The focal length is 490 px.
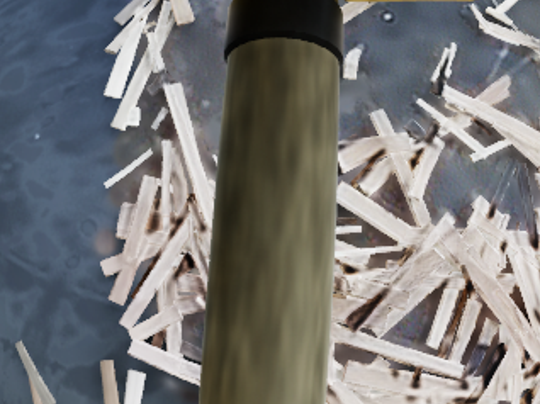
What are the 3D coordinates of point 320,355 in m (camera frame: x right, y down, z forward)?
(0.010, 0.030, 0.093)

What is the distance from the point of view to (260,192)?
0.307ft

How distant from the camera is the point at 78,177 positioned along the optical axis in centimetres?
25.8

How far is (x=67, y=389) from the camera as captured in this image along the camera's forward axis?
0.785 ft

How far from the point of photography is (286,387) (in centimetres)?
8.7

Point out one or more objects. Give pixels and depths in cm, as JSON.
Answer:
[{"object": "wooden handled knife", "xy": [294, 95], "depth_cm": 9.7}]

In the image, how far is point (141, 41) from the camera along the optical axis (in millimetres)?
271

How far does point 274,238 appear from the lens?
0.092 m

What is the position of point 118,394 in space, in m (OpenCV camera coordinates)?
(-0.081, 0.101, 0.239)

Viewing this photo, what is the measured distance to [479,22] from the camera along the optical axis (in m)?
0.275

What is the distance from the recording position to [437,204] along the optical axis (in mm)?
257

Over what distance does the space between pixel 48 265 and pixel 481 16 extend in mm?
291
